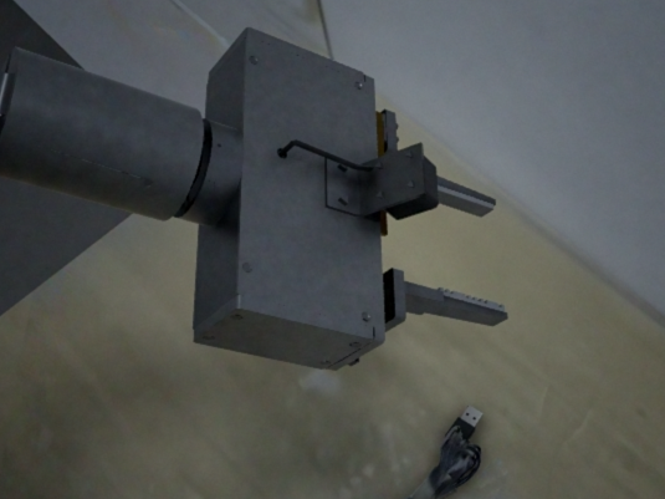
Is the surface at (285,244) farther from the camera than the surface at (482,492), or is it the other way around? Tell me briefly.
The surface at (482,492) is the more distant one.
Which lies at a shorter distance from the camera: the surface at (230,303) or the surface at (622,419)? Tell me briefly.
It's the surface at (230,303).
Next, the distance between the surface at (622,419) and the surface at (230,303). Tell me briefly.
approx 37.5 cm
